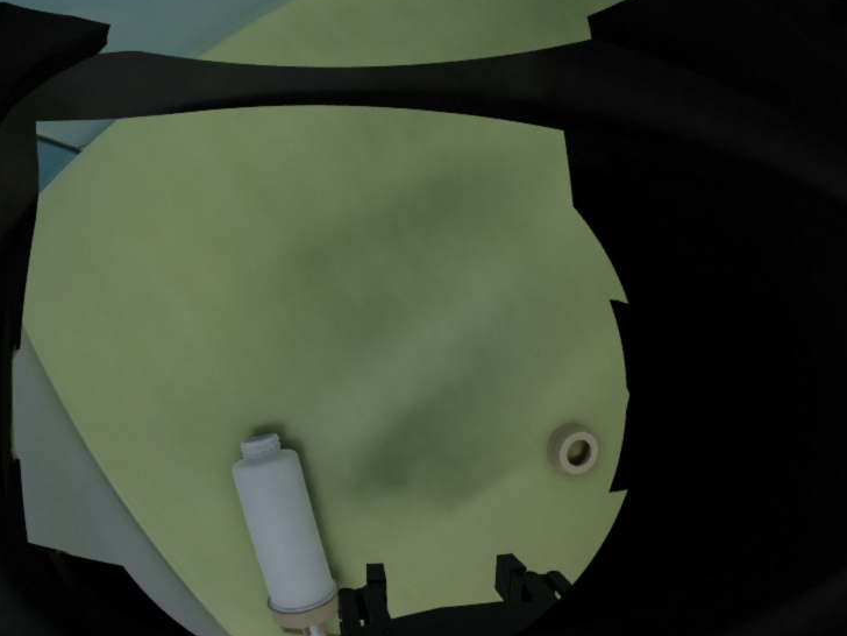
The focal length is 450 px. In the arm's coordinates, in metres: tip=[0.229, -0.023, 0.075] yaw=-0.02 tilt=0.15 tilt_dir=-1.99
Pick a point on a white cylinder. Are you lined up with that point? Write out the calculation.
White cylinder: at (276, 475)
Going straight down, the gripper lands at: (422, 501)
Offset right in the image ≈ -0.089 m
Offset up in the image ≈ 0.031 m
Image right, in the arm's axes = (cos(yaw), sin(yaw)) = (cos(-0.02), sin(-0.02)) = (1.000, -0.020)
Image up, in the arm's axes = (-sin(yaw), cos(yaw)) = (0.020, 1.000)
Move = offset right × image right + offset up × image up = -0.089 × (1.000, -0.020) + 0.031 × (0.020, 1.000) = (-0.088, 0.033) m
Target = tip + move = (0.229, -0.023) + (-0.088, 0.033) = (0.141, 0.010) m
Length of the move = √((-0.088)² + 0.033²) = 0.094 m
Lined up (within 0.02 m)? 0.094 ≥ 0.02, so no
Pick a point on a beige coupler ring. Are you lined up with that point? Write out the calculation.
Beige coupler ring: at (560, 435)
Going straight down, the gripper lands at: (422, 501)
Offset right in the image ≈ 0.092 m
Offset up in the image ≈ 0.045 m
Image right, in the arm's axes = (cos(yaw), sin(yaw)) = (cos(-0.02), sin(-0.02)) = (1.000, -0.020)
Image up, in the arm's axes = (-sin(yaw), cos(yaw)) = (0.020, 1.000)
Move = offset right × image right + offset up × image up = 0.092 × (1.000, -0.020) + 0.045 × (0.020, 1.000) = (0.093, 0.043) m
Target = tip + move = (0.229, -0.023) + (0.093, 0.043) = (0.322, 0.020) m
Length of the move = √(0.093² + 0.043²) = 0.102 m
Lined up (within 0.02 m)? 0.102 ≥ 0.02, so no
